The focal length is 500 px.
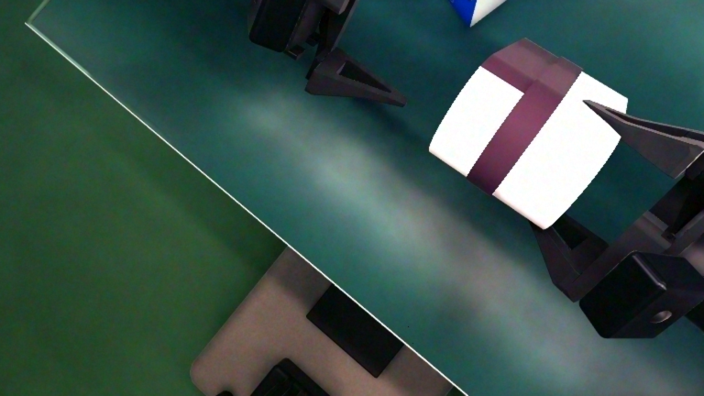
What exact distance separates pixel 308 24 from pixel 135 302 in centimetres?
117.3

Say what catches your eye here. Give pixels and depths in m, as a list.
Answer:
- white rounded speaker (509, 99): 0.299 m

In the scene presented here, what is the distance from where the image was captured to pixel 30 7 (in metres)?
1.478

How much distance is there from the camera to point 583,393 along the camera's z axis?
0.486 metres

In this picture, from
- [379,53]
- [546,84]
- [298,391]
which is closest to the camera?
[546,84]

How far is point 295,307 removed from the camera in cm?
109.0

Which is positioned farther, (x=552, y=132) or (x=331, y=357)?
(x=331, y=357)

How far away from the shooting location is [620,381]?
483 millimetres

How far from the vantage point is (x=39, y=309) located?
1.363 m

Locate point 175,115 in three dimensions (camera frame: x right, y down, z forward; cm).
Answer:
(-20.2, -9.4, 57.1)

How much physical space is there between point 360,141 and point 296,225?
4.50 inches

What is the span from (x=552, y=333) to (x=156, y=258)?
3.655 ft

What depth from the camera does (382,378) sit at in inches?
41.37

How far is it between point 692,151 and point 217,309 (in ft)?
3.975

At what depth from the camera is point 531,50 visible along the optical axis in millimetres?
371

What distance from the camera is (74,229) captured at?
4.522ft

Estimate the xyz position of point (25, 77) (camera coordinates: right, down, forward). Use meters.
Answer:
(-0.953, -0.352, 1.453)

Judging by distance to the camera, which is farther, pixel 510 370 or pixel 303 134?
pixel 303 134
